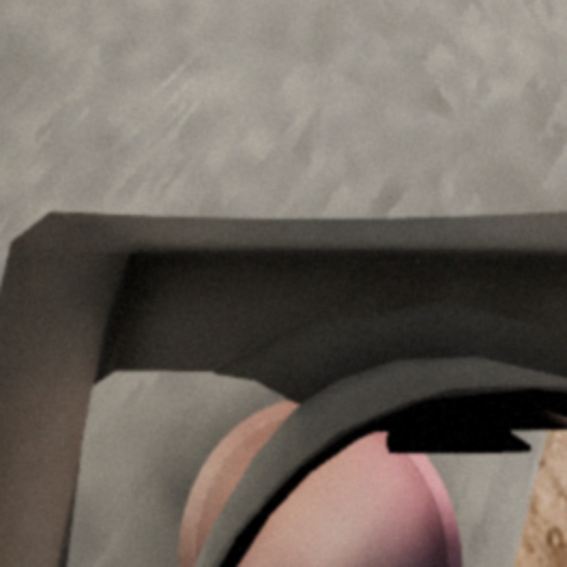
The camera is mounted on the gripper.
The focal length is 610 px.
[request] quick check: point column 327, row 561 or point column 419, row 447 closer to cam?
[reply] point column 419, row 447
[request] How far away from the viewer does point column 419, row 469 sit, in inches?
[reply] about 5.3in
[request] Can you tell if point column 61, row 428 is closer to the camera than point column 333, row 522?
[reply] yes
